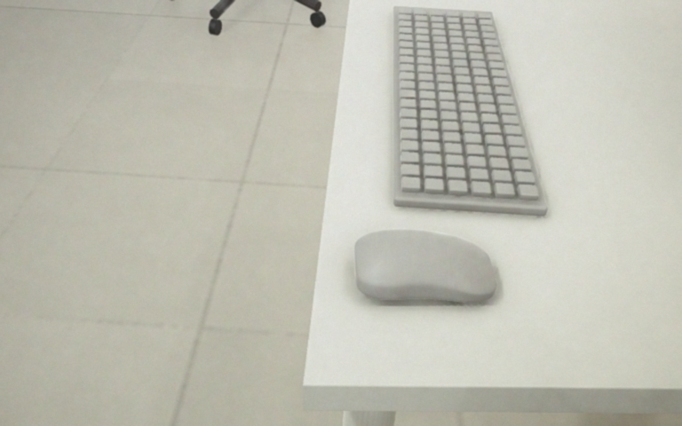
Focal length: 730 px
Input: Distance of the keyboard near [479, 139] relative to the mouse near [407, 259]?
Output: about 200 mm
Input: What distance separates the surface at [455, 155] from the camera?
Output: about 630 mm
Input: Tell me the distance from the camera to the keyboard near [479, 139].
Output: about 652 mm
